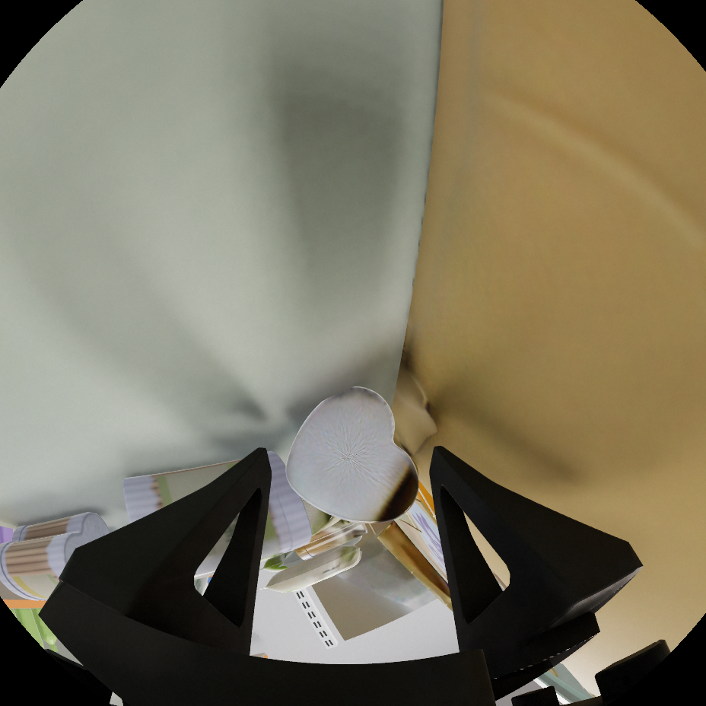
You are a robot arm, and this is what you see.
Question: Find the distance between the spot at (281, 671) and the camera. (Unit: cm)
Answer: It's 2.2 centimetres away.

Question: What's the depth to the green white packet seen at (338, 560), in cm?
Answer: 26.2 centimetres, roughly.

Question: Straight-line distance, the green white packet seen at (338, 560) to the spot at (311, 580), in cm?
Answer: Around 3.9 centimetres.

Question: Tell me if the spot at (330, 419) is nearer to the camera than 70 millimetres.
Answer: no

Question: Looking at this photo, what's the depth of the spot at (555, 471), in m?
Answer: Somewhere near 0.060 metres.

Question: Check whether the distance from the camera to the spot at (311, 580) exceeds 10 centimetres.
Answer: yes

